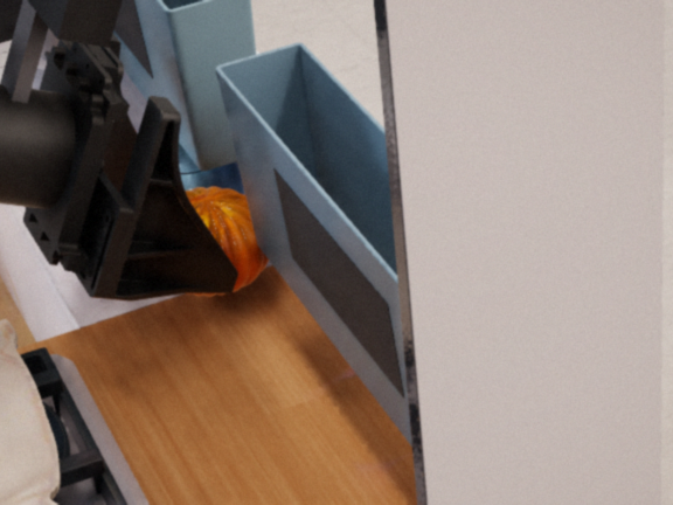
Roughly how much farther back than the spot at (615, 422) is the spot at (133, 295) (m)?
That's about 0.256 m.

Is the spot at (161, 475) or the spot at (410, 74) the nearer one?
That would be the spot at (410, 74).

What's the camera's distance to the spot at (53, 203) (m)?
Close to 0.951 m.

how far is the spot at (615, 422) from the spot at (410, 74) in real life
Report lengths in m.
Just about 0.177 m.

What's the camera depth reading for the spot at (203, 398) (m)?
Somewhere near 0.962 m.

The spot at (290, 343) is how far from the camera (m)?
It's 0.993 m away.

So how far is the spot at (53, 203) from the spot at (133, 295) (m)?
Around 0.059 m.

